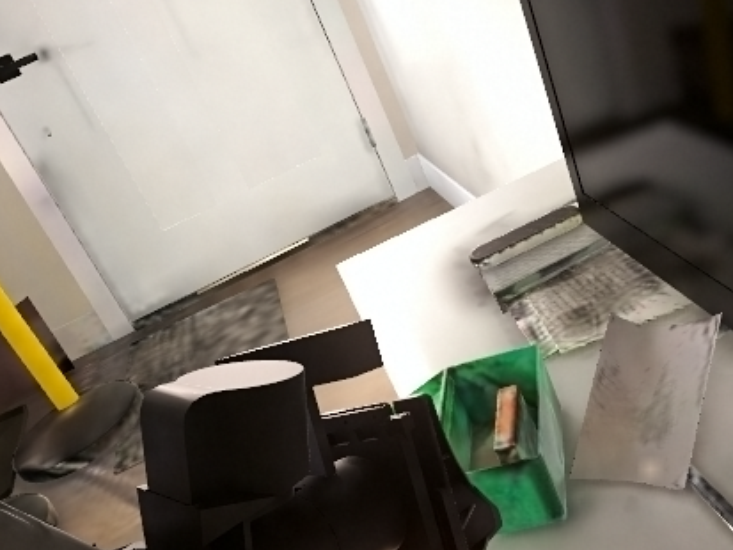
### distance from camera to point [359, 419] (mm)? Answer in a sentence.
Point [359, 419] has a depth from the camera of 487 mm.

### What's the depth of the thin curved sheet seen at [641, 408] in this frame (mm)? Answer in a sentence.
In camera coordinates, the thin curved sheet seen at [641, 408] has a depth of 689 mm.

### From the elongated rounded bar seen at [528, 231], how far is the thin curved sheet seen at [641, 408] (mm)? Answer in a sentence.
The 3D distance between the elongated rounded bar seen at [528, 231] and the thin curved sheet seen at [641, 408] comes to 341 mm.

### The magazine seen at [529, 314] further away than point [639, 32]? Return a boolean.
True

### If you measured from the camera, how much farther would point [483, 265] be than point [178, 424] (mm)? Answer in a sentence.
The extra depth of point [483, 265] over point [178, 424] is 608 mm.

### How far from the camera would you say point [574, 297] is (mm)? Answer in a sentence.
The range from the camera to point [574, 297] is 882 mm.

